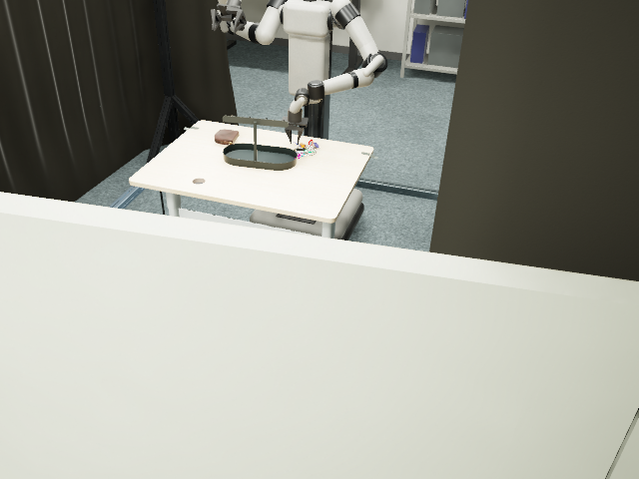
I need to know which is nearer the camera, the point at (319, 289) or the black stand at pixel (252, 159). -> point at (319, 289)
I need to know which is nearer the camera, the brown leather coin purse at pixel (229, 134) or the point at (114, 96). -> brown leather coin purse at pixel (229, 134)
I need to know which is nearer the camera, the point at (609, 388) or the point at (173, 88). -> point at (609, 388)
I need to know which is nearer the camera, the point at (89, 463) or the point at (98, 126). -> point at (89, 463)
